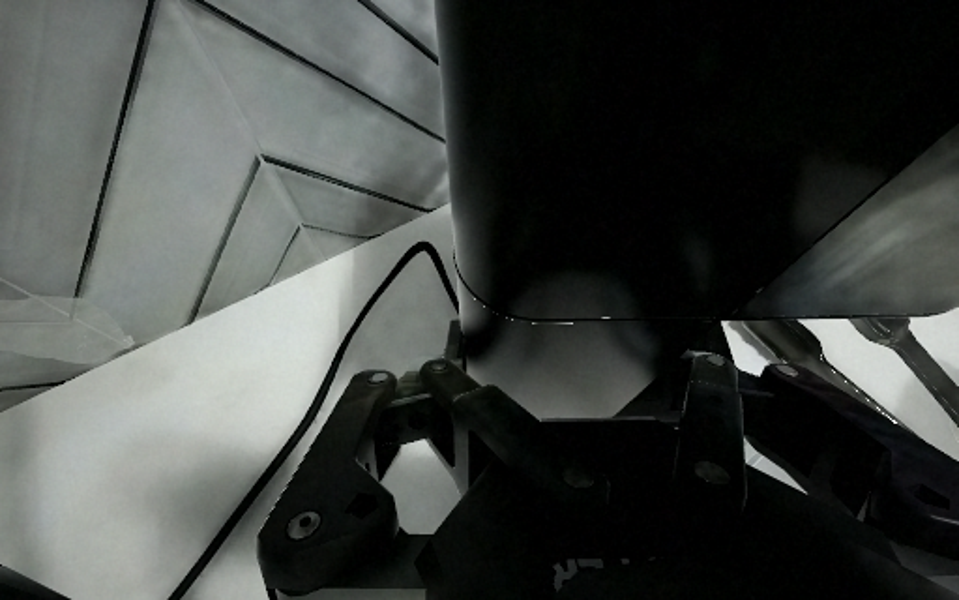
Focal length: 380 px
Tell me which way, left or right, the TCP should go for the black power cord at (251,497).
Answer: Left.
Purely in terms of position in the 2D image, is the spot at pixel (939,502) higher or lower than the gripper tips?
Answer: In the 2D image, the spot at pixel (939,502) appears lower than the gripper tips.
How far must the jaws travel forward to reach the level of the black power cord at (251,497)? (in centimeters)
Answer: Around 0.9 centimeters forward.
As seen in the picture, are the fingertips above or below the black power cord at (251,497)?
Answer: In the picture, the fingertips are above the black power cord at (251,497).
